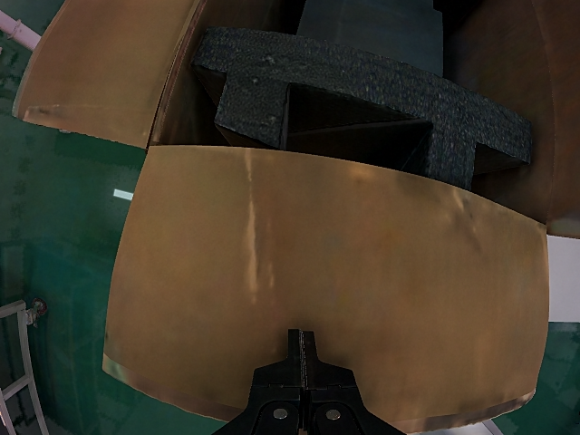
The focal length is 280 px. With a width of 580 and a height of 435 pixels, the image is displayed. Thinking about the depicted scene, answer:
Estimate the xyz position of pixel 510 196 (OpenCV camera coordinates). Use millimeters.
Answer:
(189, -18, 186)

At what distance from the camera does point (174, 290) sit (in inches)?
4.70

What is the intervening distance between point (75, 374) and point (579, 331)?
2.681 metres

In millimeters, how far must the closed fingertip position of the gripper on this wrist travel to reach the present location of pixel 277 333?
12

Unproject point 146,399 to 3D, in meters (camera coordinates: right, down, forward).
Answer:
(-0.582, 0.736, 0.854)

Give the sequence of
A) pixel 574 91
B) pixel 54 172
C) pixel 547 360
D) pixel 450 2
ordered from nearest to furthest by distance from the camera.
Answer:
pixel 574 91 → pixel 450 2 → pixel 54 172 → pixel 547 360

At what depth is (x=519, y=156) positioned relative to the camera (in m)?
0.160

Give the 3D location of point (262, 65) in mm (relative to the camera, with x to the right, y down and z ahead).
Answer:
(-17, -94, 155)

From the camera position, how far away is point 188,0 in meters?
0.139

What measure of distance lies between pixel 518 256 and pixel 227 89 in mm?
212

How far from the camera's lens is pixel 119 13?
13.4 centimetres

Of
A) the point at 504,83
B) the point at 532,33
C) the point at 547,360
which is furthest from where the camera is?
the point at 547,360

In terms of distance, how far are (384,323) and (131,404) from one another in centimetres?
126.1

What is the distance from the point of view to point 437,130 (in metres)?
0.158

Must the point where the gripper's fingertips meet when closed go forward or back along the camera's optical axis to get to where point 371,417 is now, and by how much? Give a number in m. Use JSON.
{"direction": "back", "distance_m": 0.054}

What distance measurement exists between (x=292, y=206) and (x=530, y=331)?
0.172 meters

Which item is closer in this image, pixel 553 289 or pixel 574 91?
pixel 574 91

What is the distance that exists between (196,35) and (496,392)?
0.965 feet

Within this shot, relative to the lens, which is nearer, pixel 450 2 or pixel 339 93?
pixel 339 93

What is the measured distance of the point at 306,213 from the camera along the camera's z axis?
135 mm

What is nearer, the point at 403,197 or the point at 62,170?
the point at 403,197

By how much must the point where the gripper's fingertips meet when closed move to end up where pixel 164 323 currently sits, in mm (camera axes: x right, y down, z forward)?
(-63, -7, 1)

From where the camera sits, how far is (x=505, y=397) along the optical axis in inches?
4.29

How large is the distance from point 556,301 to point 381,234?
0.308 meters

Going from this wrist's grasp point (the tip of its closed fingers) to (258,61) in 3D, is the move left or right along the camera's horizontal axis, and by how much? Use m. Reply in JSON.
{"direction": "left", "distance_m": 0.024}

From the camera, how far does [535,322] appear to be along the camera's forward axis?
0.121 meters

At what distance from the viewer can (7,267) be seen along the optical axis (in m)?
0.826
